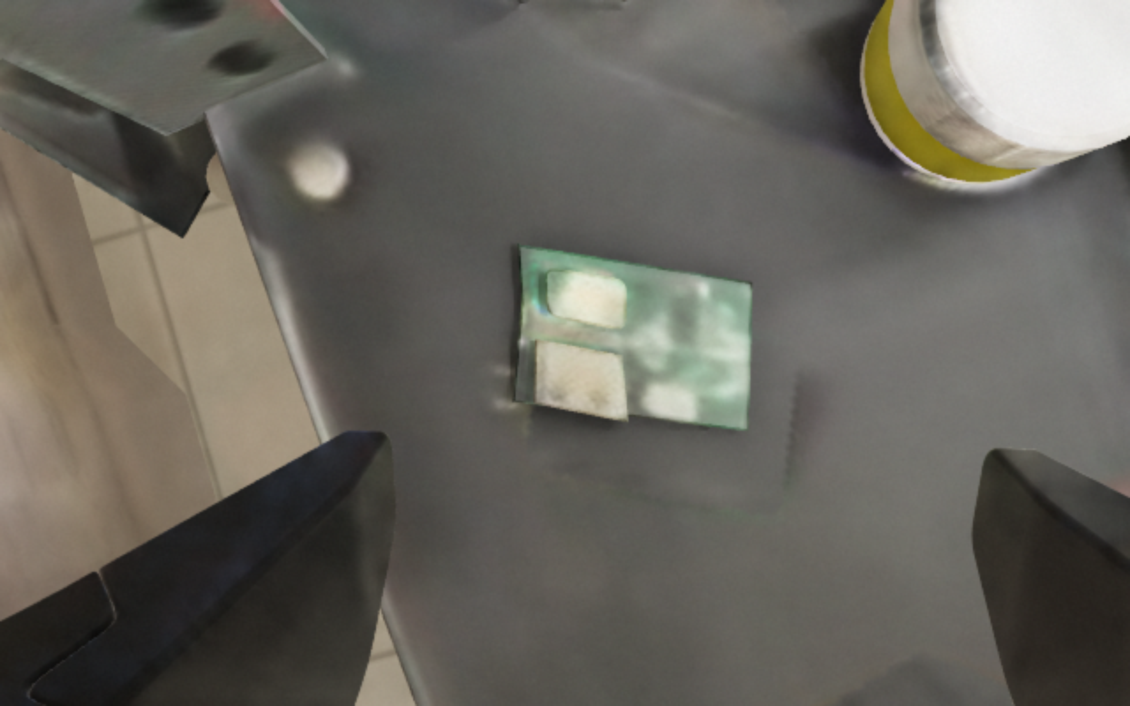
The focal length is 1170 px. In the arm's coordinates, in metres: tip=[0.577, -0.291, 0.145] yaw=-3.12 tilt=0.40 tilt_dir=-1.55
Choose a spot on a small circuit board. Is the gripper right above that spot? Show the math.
Small circuit board: at (685, 329)
Spot straight below the gripper: (656, 423)
Offset right in the picture ~ 0.004 m
Offset up in the picture ~ 0.016 m
Picture right, in the arm's axes = (cos(yaw), sin(yaw)) = (cos(-3.12), sin(-3.12)) = (-1.000, -0.022)
Picture up, in the arm's axes = (-sin(yaw), cos(yaw)) = (0.022, -1.000)
Move = offset right * picture right + offset up * picture up = 0.004 * (-1.000, -0.022) + 0.016 * (0.022, -1.000) = (-0.004, -0.016) m
Target = tip + move = (0.577, -0.291) + (-0.004, -0.016) = (0.573, -0.307) m
Length of the move = sqrt((-0.004)**2 + (-0.016)**2) = 0.016 m
Lined up (within 0.02 m)? 0.016 < 0.02, so yes
